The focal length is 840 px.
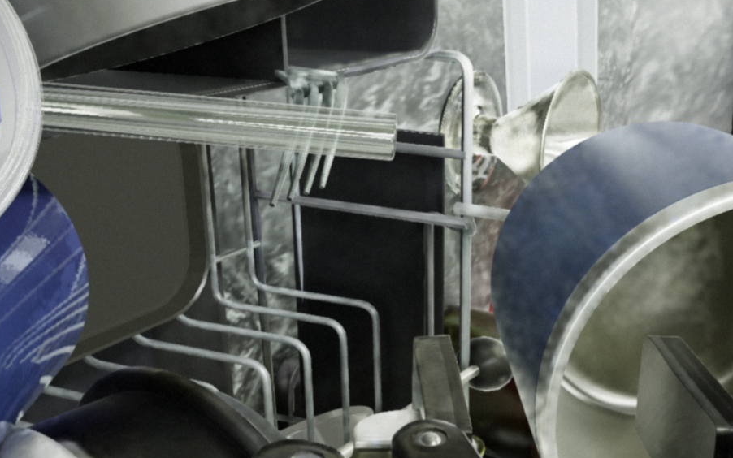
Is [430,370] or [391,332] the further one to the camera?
[391,332]

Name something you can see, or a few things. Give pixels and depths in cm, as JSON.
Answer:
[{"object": "fork", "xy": [302, 79], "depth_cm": 22.2}]

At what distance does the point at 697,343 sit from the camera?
23.2 centimetres

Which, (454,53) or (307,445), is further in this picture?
(454,53)

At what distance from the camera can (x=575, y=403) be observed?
0.757 feet

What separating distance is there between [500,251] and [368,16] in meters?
0.123

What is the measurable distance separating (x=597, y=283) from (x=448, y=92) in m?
0.485

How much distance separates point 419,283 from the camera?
351 mm

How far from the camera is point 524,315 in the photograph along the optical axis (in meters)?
0.182

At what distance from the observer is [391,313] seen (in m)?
0.364

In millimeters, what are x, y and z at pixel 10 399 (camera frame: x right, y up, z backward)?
(-74, -36, -175)

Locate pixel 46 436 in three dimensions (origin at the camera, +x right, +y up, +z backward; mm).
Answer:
(-70, -46, -183)

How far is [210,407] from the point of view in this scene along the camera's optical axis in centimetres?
20.0

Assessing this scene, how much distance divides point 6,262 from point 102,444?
0.046 m

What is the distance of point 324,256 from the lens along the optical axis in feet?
1.240

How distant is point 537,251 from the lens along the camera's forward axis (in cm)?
19.0

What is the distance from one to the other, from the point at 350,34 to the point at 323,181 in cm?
12.3

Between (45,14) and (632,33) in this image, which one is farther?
(632,33)
